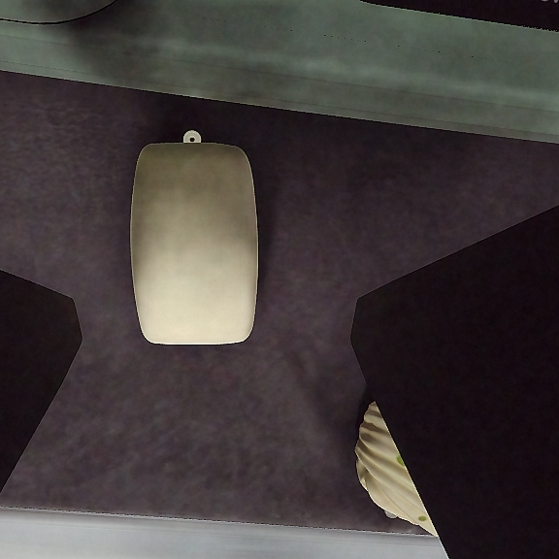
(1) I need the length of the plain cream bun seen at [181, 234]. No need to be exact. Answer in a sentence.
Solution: A ruler laid along the plain cream bun seen at [181, 234] would read about 3 inches.
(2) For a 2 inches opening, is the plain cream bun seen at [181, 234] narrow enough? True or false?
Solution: true
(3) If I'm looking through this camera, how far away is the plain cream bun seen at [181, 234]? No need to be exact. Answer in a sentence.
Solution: The plain cream bun seen at [181, 234] appears at a camera distance of 4 inches.
